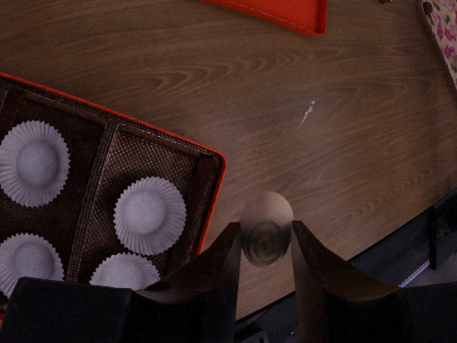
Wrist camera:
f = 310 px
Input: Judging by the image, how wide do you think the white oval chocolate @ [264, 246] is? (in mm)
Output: 22 millimetres.
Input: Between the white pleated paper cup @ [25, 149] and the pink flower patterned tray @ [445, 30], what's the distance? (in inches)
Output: 31.5 inches.
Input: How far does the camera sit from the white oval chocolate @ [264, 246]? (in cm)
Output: 14.1 centimetres.
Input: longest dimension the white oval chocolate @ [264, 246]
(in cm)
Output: 3.7 centimetres.
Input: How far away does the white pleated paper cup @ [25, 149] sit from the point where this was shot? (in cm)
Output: 23.8 centimetres.
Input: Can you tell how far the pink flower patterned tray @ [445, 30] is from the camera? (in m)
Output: 0.557 metres.
